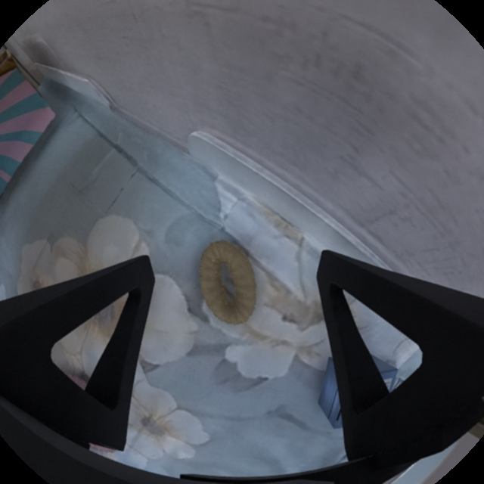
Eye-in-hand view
Looking at the picture, what's the actual width of the beige hair tie? Tell me briefly. Answer: That'd be about 2.9 cm.
How long is the beige hair tie, as best you can tell? Tell me briefly. Answer: Roughly 4.7 cm.
